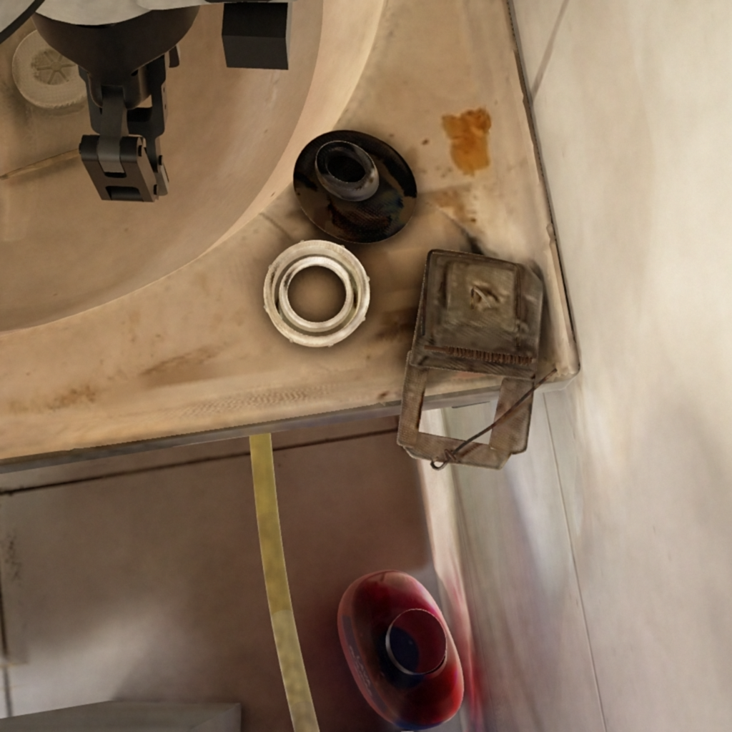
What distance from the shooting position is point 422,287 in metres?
0.638

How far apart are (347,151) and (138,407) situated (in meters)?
0.154

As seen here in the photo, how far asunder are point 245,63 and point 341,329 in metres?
0.141

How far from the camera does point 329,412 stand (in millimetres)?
629

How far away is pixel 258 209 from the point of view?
0.762 meters

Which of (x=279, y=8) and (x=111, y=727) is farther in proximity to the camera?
(x=111, y=727)

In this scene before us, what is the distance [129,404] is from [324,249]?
115 millimetres

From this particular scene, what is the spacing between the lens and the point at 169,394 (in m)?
0.642

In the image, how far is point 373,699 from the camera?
1.350m

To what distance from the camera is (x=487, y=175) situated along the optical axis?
0.670 metres

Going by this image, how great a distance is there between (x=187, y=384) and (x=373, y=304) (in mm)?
94

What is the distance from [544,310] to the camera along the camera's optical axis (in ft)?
2.112

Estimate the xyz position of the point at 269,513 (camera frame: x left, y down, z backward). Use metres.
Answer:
(0.075, 0.115, -1.088)

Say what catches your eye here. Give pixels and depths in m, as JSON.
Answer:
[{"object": "black round fitting", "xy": [355, 170], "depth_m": 0.661}, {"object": "white plastic ring", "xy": [352, 285], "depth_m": 0.649}, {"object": "yellow hose", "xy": [267, 520], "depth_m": 1.085}, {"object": "rusty metal bracket", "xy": [461, 306], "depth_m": 0.636}]

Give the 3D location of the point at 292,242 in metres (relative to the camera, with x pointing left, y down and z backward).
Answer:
(0.035, -0.058, -0.660)

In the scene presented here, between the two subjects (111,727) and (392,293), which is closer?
(392,293)

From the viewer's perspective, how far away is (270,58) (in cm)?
55.6

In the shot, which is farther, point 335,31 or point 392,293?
point 335,31
